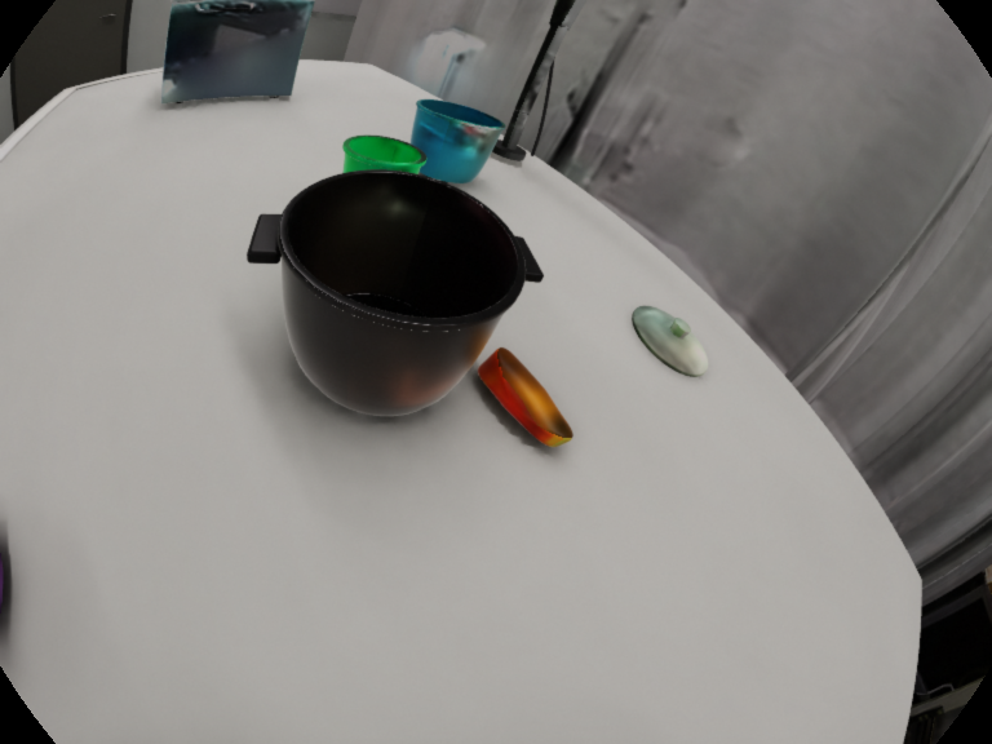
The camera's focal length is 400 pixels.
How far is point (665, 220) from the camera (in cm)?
60.5
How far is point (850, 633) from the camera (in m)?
0.19
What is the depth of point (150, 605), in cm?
9.4
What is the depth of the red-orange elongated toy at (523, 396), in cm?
22.4
